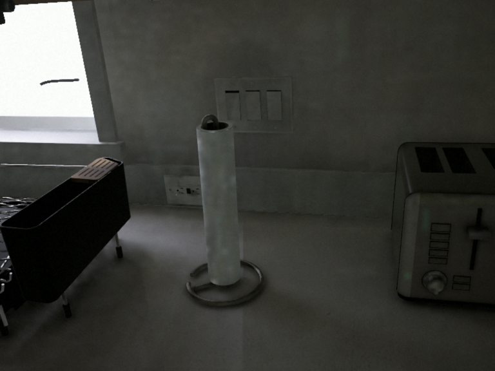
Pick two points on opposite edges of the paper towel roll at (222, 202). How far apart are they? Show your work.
Actual size ≈ 5.8 cm
Edge pixels: (202, 204), (237, 202)
Size in pixels = √((237 − 202)² + (204 − 202)²) = 35 px
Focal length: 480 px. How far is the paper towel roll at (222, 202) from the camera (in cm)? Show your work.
Depth = focal length × actual size / size in pixels = 480 × 5.8 / 35 = 79.5 cm
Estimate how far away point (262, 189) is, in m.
1.108
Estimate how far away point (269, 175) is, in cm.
109.0
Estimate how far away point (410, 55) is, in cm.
92.6
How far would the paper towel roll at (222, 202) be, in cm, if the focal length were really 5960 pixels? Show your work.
Depth = focal length × actual size / size in pixels = 5960 × 5.8 / 35 = 987.7 cm
